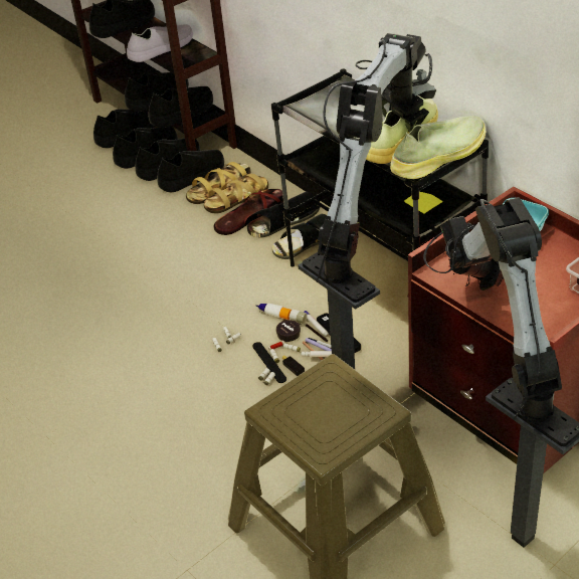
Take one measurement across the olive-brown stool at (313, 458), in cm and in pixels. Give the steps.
Physical size ≈ 38.8 cm
Edges: (280, 387), (357, 549)
Size in the image = sqrt((357 - 280)^2 + (549 - 387)^2) = 179 px
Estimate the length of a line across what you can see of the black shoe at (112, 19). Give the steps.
Physical size ≈ 22.5 cm
Edges: (89, 19), (152, 19)
Size in the image = 152 - 89 = 63 px
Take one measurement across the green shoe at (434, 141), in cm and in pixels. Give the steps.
Physical size ≈ 11.2 cm
Edges: (426, 123), (445, 163)
Size in the image = sqrt((445 - 426)^2 + (163 - 123)^2) = 44 px
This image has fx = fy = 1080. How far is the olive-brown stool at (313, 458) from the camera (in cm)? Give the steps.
Distance = focal length * physical size / size in the image = 1080 * 38.8 / 179 = 234.1 cm
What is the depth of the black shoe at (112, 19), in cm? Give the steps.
Distance = focal length * physical size / size in the image = 1080 * 22.5 / 63 = 385.7 cm
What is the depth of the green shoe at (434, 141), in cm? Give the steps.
Distance = focal length * physical size / size in the image = 1080 * 11.2 / 44 = 274.9 cm
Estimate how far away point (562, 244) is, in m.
2.694
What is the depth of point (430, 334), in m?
2.691
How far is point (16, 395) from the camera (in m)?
2.951
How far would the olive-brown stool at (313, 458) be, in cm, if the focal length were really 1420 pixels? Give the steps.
Distance = focal length * physical size / size in the image = 1420 * 38.8 / 179 = 307.8 cm
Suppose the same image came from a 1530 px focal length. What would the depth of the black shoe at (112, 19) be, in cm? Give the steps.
Distance = focal length * physical size / size in the image = 1530 * 22.5 / 63 = 546.4 cm
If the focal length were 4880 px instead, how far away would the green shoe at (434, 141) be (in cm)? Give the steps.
Distance = focal length * physical size / size in the image = 4880 * 11.2 / 44 = 1242.2 cm
